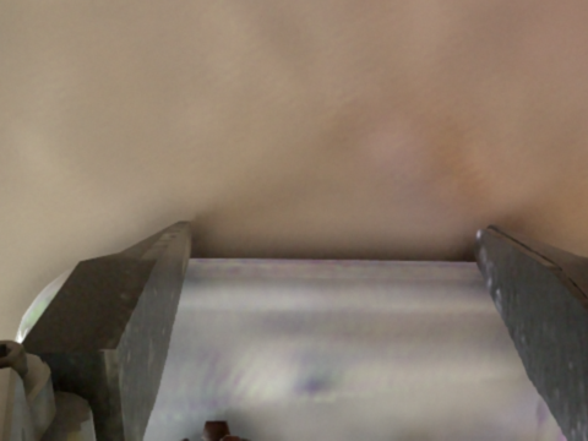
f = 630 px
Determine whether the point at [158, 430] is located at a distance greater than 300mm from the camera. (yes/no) no
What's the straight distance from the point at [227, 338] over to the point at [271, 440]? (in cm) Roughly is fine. 3cm
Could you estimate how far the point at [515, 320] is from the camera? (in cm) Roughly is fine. 11cm
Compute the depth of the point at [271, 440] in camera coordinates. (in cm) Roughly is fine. 15cm
